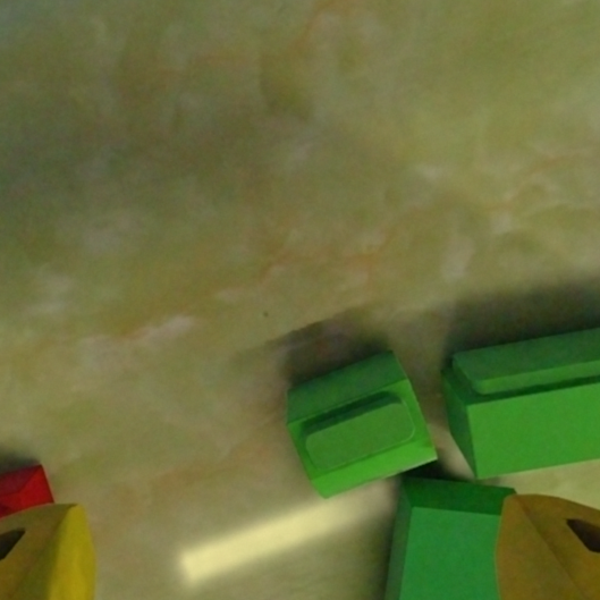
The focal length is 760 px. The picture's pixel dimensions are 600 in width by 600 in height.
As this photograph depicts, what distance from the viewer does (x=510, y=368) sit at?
0.189m

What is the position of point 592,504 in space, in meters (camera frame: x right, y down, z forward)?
(0.084, 0.059, 0.222)

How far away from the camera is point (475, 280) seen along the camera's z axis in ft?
0.689

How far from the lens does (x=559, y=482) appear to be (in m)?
0.221

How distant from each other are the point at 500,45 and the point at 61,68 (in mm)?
115

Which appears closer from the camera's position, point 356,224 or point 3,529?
point 3,529

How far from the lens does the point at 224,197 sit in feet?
0.674

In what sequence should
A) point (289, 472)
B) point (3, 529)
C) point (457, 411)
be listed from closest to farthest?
point (3, 529)
point (457, 411)
point (289, 472)

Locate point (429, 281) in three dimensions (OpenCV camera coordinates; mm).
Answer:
(35, -5, 210)

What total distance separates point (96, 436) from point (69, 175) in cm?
7.5

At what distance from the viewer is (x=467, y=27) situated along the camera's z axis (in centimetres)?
19.8

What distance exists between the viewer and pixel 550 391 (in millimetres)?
182

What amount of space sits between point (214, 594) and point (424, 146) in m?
0.144

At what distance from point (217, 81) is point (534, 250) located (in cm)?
9.7

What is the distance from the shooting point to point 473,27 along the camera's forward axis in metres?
0.198

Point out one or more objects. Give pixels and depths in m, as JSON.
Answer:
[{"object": "green toy brick", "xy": [328, 423], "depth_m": 0.183}]

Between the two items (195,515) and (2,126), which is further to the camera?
(195,515)

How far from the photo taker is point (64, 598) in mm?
82
